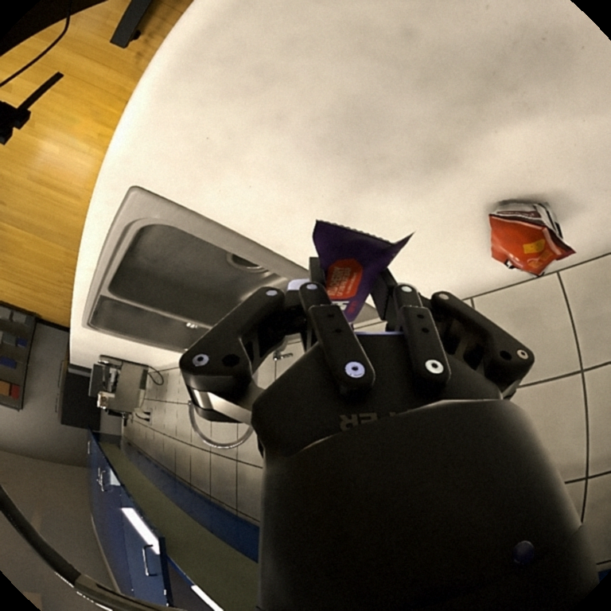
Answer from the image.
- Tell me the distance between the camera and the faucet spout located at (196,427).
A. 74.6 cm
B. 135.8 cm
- A. 74.6 cm
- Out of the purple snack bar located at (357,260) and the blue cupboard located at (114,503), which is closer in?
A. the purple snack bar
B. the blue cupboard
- A. the purple snack bar
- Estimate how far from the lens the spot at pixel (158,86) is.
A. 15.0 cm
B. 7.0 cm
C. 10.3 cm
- A. 15.0 cm
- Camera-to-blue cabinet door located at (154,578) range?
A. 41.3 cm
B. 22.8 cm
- A. 41.3 cm
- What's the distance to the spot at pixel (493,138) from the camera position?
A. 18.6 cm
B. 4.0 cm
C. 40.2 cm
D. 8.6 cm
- A. 18.6 cm
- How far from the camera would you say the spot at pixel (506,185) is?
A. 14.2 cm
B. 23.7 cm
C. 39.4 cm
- B. 23.7 cm
